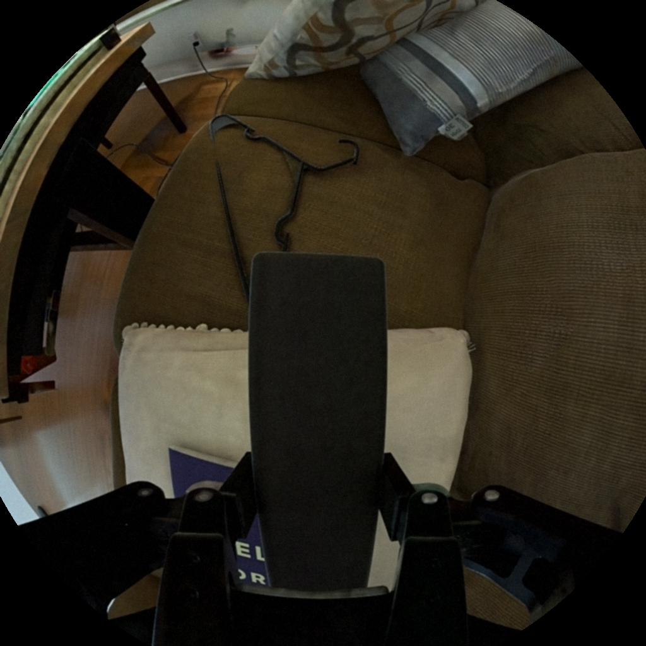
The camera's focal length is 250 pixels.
Can you tell how far the grey striped pillow at (428, 74) is from the camera?
(A) 22.3 cm
(B) 9.1 cm
(C) 5.8 cm
(D) 14.2 cm

(A) 22.3 cm

Need depth of the dark grey block at (292, 415) from the camera.
(A) 23.2 cm
(B) 13.8 cm
(C) 4.9 cm
(D) 8.2 cm

(D) 8.2 cm

For this image, determine the depth of the surface at (144, 329).
(A) 55.2 cm
(B) 28.7 cm
(C) 106.2 cm

(B) 28.7 cm

Is the surface at (165, 243) in excess of 23 cm from the lens?
(A) No
(B) Yes

(B) Yes

I want to know how far the grey striped pillow at (428, 74) is from the dark grey block at (292, 415).
(A) 46.1 cm
(B) 172.9 cm
(C) 89.3 cm

(A) 46.1 cm

Work out how far the surface at (211, 440) is from the camera's viewpoint.
(A) 29.7 cm
(B) 18.4 cm
(C) 48.0 cm
(D) 11.4 cm

(B) 18.4 cm

Pick the nearer of the surface at (279, 373) and the surface at (272, 91).
(A) the surface at (272, 91)
(B) the surface at (279, 373)

(B) the surface at (279, 373)

